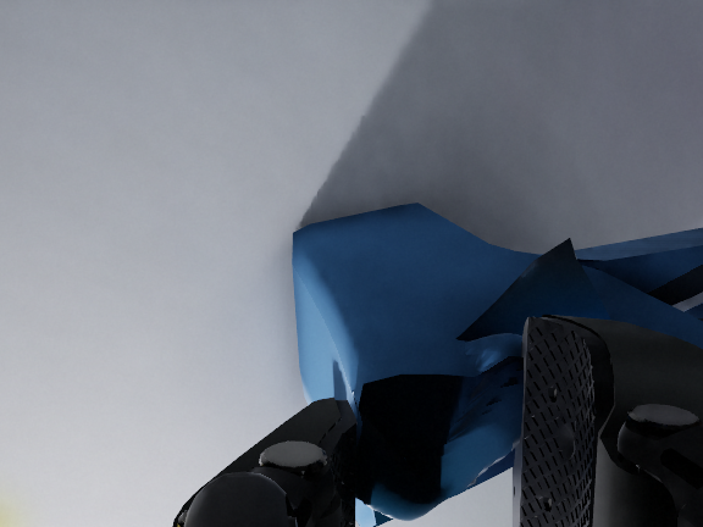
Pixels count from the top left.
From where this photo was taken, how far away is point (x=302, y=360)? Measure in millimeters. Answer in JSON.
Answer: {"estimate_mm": 197}
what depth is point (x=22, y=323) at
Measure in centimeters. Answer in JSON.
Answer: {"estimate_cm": 16.9}
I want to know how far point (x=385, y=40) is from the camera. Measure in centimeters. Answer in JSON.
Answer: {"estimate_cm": 20.6}
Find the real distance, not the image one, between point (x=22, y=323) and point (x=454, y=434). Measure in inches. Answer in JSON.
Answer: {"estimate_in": 4.4}
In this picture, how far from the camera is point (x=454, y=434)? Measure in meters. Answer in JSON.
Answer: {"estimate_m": 0.122}
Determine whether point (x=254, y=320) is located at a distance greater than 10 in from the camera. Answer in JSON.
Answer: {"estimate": false}
